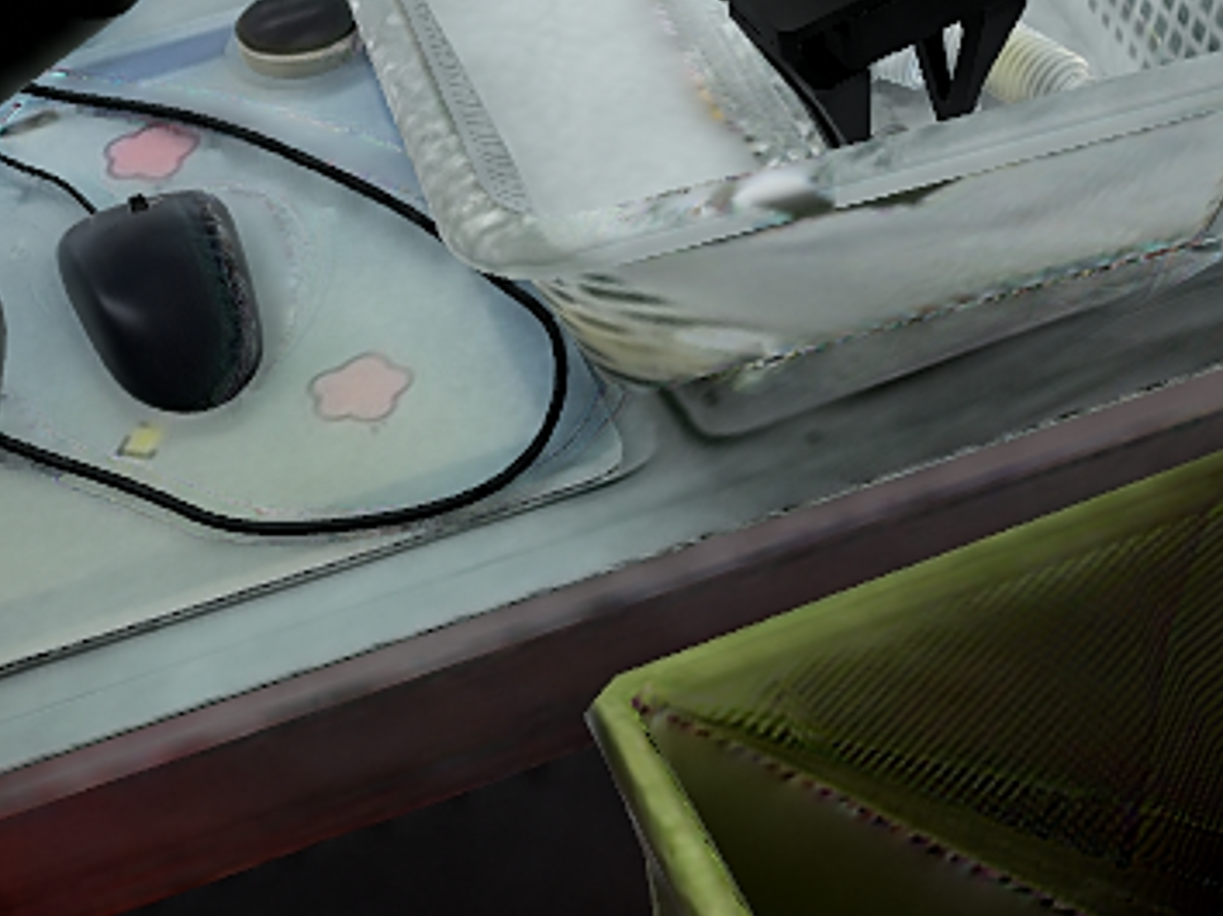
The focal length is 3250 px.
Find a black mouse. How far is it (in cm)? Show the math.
Location: (164, 254)
Endpoints: (84, 331), (252, 276)
Span in pixels = sqrt((252 - 84)^2 + (331 - 276)^2) = 177 px
Actual span: about 6.1 cm
Depth = focal length * actual span / span in pixels = 3250 * 6.1 / 177 = 112.0 cm
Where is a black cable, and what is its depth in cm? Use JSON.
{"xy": [519, 464], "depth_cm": 107.4}
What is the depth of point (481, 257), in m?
1.018
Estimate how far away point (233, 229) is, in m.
1.170
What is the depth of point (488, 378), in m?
1.123
